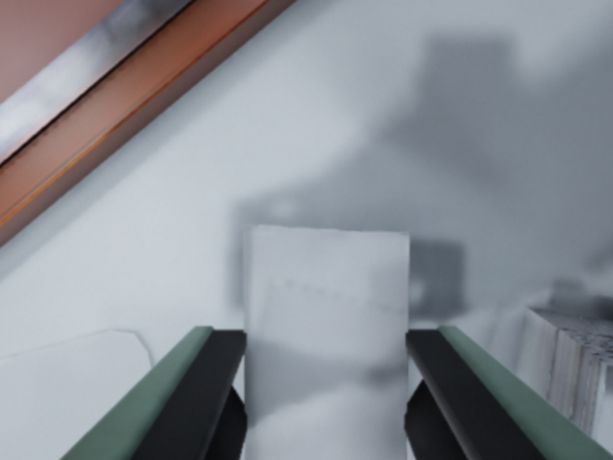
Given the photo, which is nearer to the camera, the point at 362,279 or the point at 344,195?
the point at 362,279

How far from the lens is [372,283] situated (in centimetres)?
8.0

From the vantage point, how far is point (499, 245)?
0.121 meters

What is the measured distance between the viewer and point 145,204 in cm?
11.9

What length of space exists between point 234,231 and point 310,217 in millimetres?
25

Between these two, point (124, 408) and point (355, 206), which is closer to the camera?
point (124, 408)

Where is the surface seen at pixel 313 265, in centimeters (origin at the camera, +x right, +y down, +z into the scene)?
(0.2, 0.7, 7.9)

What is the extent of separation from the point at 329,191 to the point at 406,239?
0.045m

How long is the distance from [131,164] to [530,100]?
0.129 metres

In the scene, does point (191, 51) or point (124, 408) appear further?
point (191, 51)

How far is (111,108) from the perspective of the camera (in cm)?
10.1

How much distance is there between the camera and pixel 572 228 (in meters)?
0.121

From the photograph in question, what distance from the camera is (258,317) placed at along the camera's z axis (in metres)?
0.081

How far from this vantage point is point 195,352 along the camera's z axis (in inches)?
2.85

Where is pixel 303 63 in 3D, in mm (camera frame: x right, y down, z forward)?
(-1, -53, 113)

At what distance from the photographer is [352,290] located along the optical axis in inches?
3.15

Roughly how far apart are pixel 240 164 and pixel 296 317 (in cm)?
5.7

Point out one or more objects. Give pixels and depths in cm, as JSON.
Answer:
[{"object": "white strip", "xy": [295, 290], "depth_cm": 8.0}]
